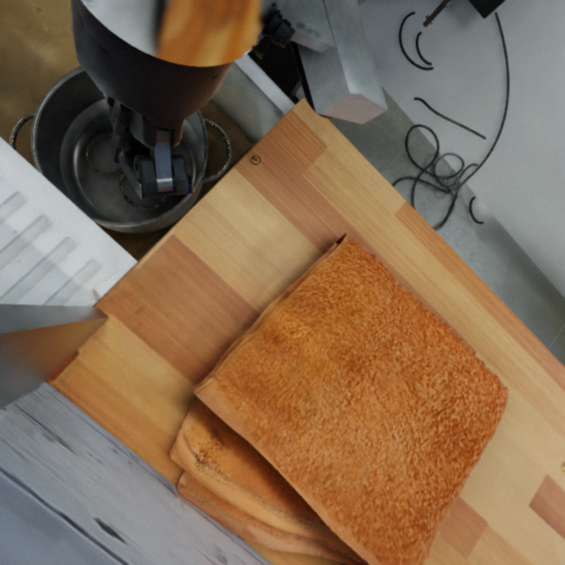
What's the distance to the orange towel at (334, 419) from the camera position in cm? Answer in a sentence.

It's 27 cm away.

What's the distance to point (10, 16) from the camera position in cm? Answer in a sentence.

It's 35 cm away.

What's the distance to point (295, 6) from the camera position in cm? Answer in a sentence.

It's 20 cm away.

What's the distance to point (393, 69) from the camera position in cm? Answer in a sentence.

It's 102 cm away.

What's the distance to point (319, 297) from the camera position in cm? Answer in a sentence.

It's 28 cm away.

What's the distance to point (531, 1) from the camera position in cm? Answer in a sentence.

It's 117 cm away.

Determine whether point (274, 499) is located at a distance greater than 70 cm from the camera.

No.

